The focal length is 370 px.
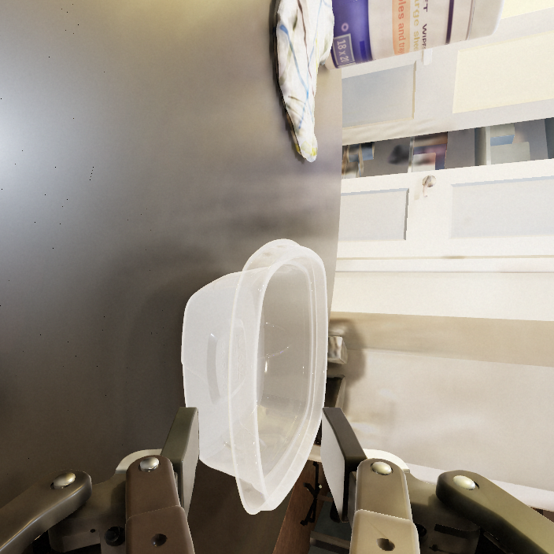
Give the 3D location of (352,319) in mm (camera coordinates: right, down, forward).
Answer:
(373, 225, 1883)

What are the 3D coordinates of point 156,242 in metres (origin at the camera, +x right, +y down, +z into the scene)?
(-0.067, -0.018, 0.203)

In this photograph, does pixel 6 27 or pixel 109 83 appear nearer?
pixel 6 27

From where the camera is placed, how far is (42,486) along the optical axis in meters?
0.08

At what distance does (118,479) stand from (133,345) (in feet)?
0.32

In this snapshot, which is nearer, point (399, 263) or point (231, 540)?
point (231, 540)

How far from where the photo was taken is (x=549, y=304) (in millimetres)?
1583

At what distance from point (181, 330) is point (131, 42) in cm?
15.1

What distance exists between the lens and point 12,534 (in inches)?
2.55

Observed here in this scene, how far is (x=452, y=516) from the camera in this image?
0.281 ft

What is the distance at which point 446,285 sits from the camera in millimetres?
1745

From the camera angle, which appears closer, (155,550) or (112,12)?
(155,550)

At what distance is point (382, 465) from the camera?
0.307 ft

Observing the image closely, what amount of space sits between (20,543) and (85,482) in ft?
0.06

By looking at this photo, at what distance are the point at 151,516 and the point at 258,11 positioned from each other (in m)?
0.38

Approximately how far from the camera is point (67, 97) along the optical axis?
6.01 inches

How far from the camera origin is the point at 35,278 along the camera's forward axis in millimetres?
135
